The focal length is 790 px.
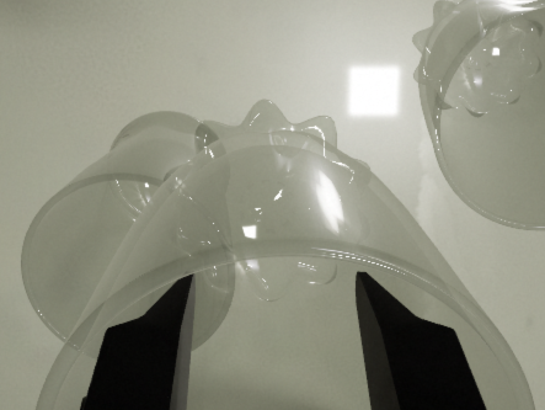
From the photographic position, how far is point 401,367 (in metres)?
0.124

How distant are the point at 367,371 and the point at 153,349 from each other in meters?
0.044

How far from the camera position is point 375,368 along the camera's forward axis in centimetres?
13.9

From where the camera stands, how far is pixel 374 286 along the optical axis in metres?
0.156

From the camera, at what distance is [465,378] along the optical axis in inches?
4.79

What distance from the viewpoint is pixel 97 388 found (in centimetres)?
11.8

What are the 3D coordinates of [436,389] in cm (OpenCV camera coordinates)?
(2.4, 2.8, 11.9)

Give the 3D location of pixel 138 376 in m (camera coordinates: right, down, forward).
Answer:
(-0.020, 0.026, 0.121)

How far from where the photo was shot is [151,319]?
0.137 metres

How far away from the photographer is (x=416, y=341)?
131mm

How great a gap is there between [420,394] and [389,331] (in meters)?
0.017

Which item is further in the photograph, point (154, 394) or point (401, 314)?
point (401, 314)

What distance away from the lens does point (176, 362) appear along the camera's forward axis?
0.411 feet

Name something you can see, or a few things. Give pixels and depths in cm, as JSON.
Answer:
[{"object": "drinking glass", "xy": [544, 110], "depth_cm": 32.1}]

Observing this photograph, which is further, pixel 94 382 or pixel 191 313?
pixel 191 313
